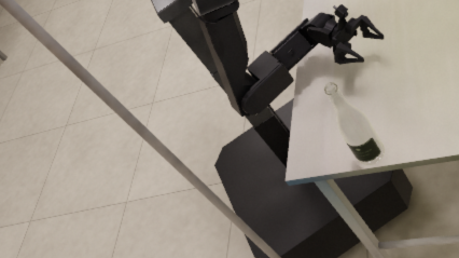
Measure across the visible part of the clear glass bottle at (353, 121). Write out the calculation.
True size: about 7.2 cm
Edges: (339, 130), (365, 115)
Apparent size = sqrt((365 - 339)^2 + (130 - 115)^2) = 30 px
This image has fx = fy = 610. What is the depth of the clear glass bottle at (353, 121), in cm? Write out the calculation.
Depth = focal length * true size / apparent size = 610 * 7.2 / 30 = 146.4 cm
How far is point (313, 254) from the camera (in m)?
2.16
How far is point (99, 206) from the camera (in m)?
2.97
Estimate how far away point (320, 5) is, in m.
2.06
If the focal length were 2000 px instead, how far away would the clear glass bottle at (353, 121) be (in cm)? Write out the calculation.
Depth = focal length * true size / apparent size = 2000 * 7.2 / 30 = 480.0 cm
